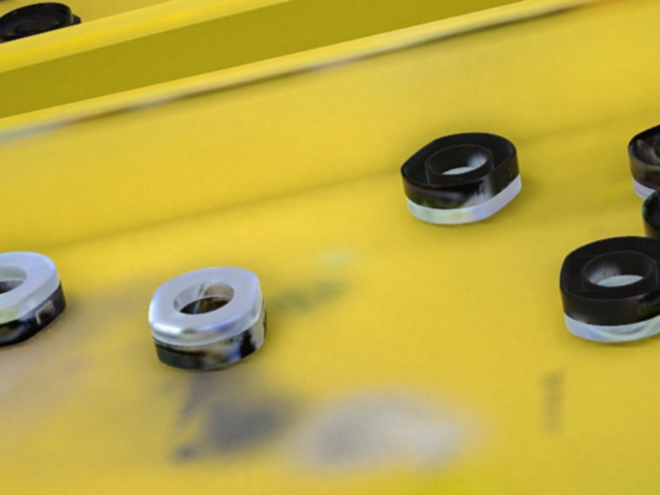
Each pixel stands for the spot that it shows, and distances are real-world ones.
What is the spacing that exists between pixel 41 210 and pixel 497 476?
0.537 ft

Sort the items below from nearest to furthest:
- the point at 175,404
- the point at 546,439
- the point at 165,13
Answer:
the point at 546,439
the point at 175,404
the point at 165,13

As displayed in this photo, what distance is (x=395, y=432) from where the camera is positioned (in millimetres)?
484

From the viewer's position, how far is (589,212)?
55.0 centimetres

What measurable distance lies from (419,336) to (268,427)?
4.2 centimetres

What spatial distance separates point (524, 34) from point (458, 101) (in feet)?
0.07

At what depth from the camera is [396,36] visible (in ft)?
1.93

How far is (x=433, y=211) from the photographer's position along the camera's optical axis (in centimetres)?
55.6

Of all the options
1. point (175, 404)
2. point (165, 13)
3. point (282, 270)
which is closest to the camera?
point (175, 404)

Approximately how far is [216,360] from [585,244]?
0.08 m

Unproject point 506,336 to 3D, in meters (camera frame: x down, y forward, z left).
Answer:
(0.019, 0.509, -0.037)

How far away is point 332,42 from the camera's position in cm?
65.8

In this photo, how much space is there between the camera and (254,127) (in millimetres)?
582

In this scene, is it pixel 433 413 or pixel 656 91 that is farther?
pixel 656 91

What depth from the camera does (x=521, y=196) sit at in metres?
0.56

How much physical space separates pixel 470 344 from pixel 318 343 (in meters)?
0.03

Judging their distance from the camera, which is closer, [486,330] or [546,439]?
[546,439]

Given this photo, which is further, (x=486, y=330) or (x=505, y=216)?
(x=505, y=216)

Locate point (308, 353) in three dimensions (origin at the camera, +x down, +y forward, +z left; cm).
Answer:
(2.3, 51.8, 0.5)

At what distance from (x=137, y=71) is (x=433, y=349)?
0.17 m

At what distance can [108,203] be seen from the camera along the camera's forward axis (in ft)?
1.91

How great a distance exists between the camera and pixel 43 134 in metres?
0.58

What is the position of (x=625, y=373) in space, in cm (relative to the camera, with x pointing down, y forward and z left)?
(2.6, 48.8, -6.0)
